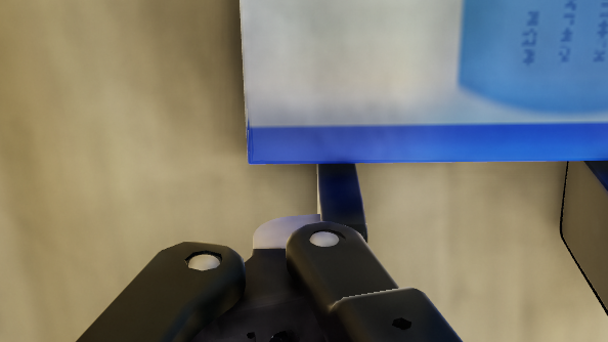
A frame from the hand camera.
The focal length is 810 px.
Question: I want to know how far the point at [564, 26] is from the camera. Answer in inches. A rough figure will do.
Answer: About 6 in from the camera.

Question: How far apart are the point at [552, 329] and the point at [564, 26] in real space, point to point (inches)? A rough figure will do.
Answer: Roughly 3 in in a straight line.

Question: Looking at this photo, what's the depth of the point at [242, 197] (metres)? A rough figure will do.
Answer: The point at [242, 197] sits about 0.17 m away.

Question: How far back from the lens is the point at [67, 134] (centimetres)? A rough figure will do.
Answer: Approximately 17 cm.

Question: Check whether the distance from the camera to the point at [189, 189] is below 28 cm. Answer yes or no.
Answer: yes

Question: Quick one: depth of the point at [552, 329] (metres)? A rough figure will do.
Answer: Approximately 0.19 m.

